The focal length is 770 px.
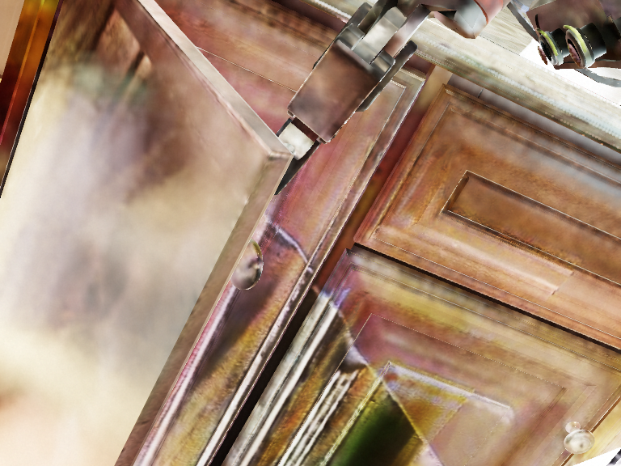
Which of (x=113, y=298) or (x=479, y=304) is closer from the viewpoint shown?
(x=113, y=298)

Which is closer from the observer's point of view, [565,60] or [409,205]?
[565,60]

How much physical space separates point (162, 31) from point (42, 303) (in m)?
0.227

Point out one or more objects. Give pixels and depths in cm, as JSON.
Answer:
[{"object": "wide drawer", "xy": [511, 187], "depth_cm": 65.5}]

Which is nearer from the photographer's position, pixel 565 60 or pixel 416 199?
pixel 565 60

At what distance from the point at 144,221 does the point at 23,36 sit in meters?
0.227

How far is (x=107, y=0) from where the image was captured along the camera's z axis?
1.622 ft

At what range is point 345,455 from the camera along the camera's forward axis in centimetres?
80.5

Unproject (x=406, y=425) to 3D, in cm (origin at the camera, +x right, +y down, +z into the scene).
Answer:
(9.8, 19.8, 78.8)

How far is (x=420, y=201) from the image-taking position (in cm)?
65.1

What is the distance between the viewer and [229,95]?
0.398 meters

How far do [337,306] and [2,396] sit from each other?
11.57 inches

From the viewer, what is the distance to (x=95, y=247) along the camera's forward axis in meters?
0.491

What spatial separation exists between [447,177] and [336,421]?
0.963ft

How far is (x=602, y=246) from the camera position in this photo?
0.687 meters

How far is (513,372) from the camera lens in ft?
2.519

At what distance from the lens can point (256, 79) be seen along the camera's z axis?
611mm

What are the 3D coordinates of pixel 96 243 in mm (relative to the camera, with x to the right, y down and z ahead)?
(-137, 7, 490)
